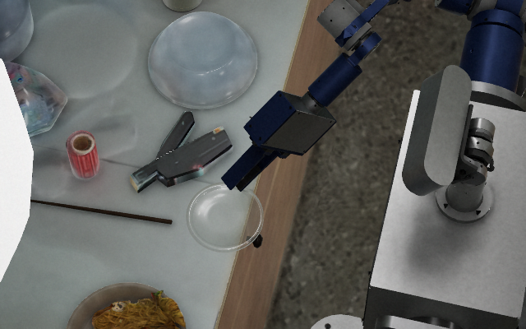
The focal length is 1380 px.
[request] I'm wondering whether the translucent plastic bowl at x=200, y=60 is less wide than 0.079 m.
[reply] No.
